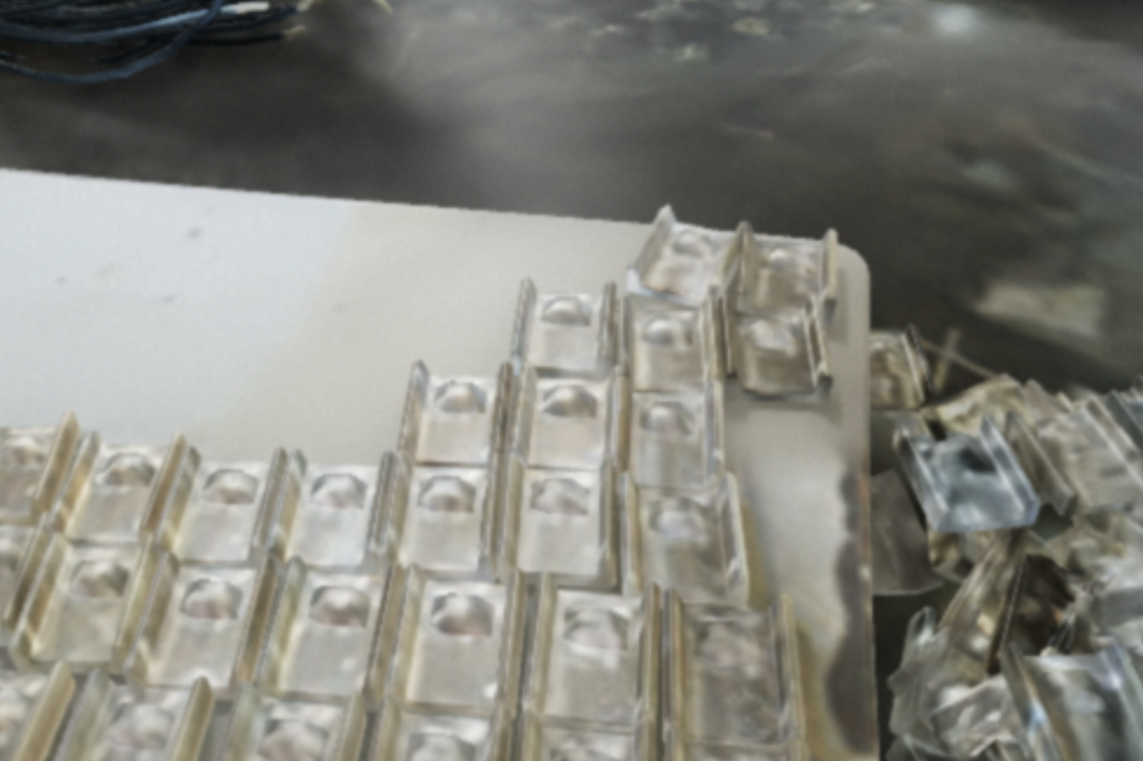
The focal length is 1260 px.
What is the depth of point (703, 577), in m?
0.134
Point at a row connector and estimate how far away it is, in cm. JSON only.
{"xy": [607, 668], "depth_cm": 12.7}
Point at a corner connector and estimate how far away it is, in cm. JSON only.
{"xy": [770, 278], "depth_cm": 17.1}
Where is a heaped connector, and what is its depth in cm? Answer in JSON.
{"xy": [966, 491], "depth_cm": 16.2}
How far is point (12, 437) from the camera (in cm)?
15.8
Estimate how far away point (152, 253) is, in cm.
19.3
